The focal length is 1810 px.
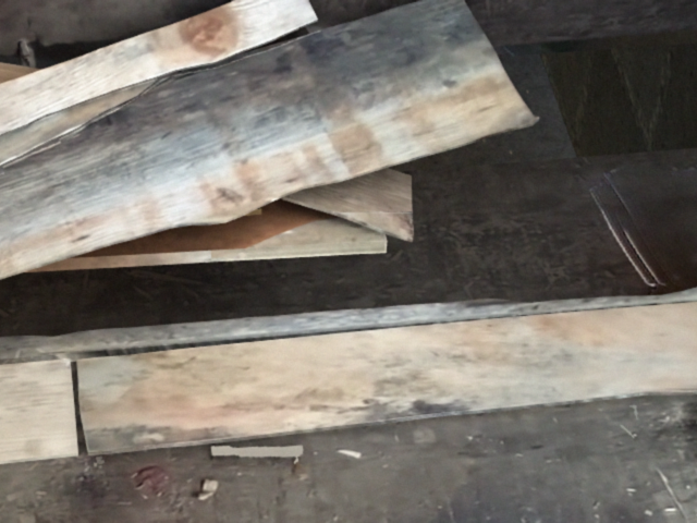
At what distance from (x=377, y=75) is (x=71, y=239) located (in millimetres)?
208

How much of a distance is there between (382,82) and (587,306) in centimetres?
17.9

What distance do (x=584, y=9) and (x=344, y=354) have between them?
0.283 metres

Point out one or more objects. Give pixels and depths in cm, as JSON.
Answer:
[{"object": "long wooden slat", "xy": [58, 90], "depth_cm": 103.7}]

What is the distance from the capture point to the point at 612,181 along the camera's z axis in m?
1.478

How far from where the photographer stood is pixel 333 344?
1034mm

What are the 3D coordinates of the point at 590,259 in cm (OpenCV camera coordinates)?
(19.0, -0.1, 141.6)

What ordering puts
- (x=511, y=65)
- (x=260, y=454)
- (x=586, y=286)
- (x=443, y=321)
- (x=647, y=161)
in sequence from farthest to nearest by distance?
(x=511, y=65), (x=647, y=161), (x=586, y=286), (x=443, y=321), (x=260, y=454)

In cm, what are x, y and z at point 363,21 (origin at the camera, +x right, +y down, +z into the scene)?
(0.9, -14.5, 108.9)

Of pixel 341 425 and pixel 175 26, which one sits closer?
pixel 341 425

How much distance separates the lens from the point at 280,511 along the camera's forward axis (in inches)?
37.79

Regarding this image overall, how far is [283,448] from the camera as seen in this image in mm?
984

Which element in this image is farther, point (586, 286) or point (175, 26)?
point (586, 286)

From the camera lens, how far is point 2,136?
1.023 meters

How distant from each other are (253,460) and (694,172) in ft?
2.086

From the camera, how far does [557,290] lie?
54.82 inches

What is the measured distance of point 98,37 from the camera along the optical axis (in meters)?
1.093

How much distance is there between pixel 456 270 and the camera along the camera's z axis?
140.1cm
